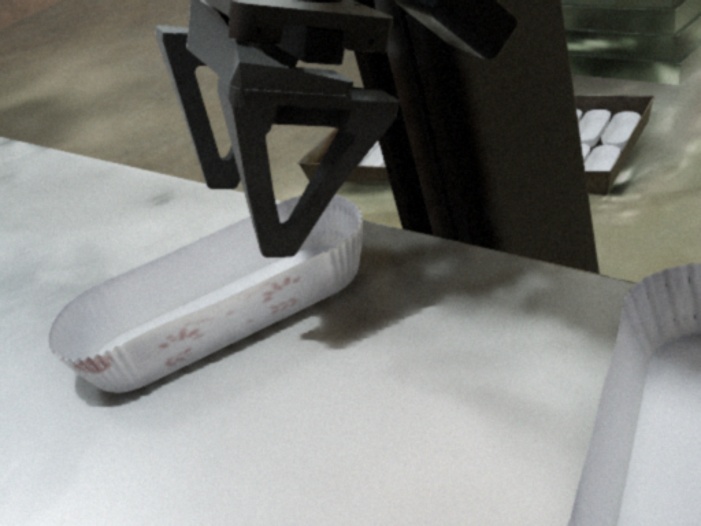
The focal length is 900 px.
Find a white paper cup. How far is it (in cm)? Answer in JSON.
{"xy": [138, 330], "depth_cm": 43.6}
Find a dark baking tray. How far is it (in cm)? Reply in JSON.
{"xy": [598, 102], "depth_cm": 222.3}
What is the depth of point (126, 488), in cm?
34.6
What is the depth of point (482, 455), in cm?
31.2
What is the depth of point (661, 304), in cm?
32.9
